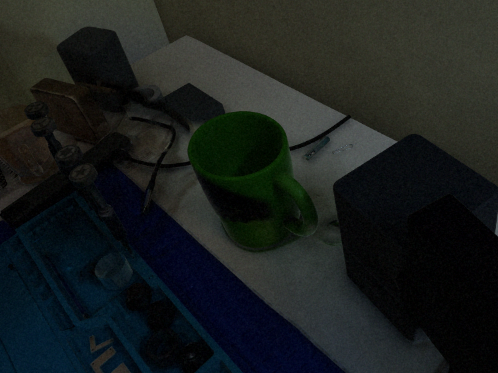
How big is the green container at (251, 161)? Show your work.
True size: about 12.8 cm
Edges: (224, 113), (276, 243)
Apparent size = sqrt((276 - 224)^2 + (243 - 113)^2) = 140 px
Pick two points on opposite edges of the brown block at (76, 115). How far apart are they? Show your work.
True size: about 9.1 cm
Edges: (52, 79), (94, 142)
Apparent size = sqrt((94 - 52)^2 + (142 - 79)^2) = 76 px
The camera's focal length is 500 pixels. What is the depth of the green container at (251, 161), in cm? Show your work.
Depth = focal length * true size / apparent size = 500 * 12.8 / 140 = 45.7 cm
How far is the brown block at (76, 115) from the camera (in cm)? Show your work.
Depth = focal length * true size / apparent size = 500 * 9.1 / 76 = 59.9 cm
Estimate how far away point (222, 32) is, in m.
0.729
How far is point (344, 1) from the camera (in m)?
0.522
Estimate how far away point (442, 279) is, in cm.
26.4
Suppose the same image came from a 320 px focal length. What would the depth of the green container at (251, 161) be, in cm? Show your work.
Depth = focal length * true size / apparent size = 320 * 12.8 / 140 = 29.3 cm
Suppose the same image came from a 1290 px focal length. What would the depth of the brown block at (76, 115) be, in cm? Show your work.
Depth = focal length * true size / apparent size = 1290 * 9.1 / 76 = 154.5 cm
